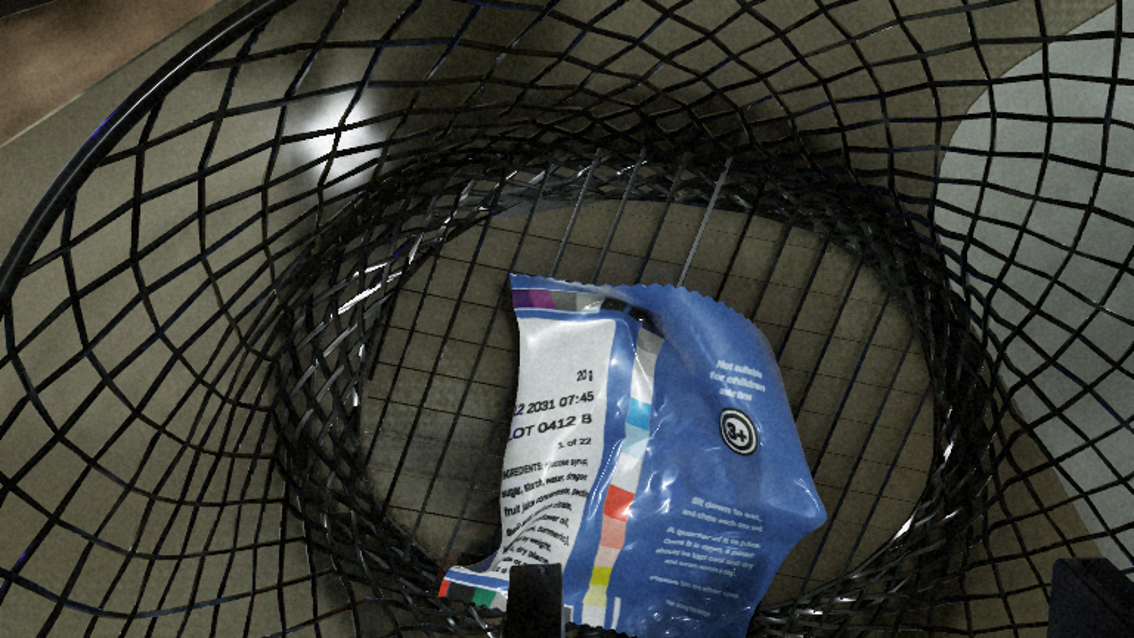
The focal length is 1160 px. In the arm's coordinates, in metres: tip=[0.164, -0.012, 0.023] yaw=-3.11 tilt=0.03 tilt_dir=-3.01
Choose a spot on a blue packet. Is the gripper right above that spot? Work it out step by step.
Blue packet: pixel (616, 381)
Where the gripper would land: (721, 456)
Gap right in the picture ≈ -0.021 m
Gap up in the picture ≈ 0.015 m
Picture right, in the arm's axes = (cos(yaw), sin(yaw)) = (cos(-3.11), sin(-3.11)) = (-1.000, -0.032)
Picture up, in the arm's axes = (-sin(yaw), cos(yaw)) = (0.032, -1.000)
Move = gap right · picture right + gap up · picture up = -0.021 · (-1.000, -0.032) + 0.015 · (0.032, -1.000) = (0.021, -0.014) m
Target = tip + move = (0.164, -0.012) + (0.021, -0.014) = (0.185, -0.026) m
Length of the move = √(0.021² + (-0.014)²) = 0.025 m
Lined up (within 0.02 m)? 0.025 ≥ 0.02, so no
